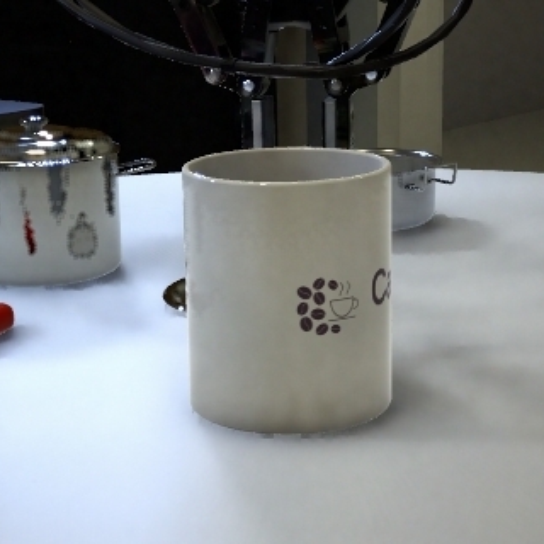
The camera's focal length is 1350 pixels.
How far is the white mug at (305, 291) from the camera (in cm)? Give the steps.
Physical span ~ 7.9 cm
Edges: (185, 291), (390, 291)
Apparent span = 390 - 185 = 205 px
Distance = focal length * physical span / apparent span = 1350 * 7.9 / 205 = 52.0 cm
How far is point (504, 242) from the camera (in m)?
0.806
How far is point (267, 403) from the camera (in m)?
0.508
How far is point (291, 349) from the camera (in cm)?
50.1
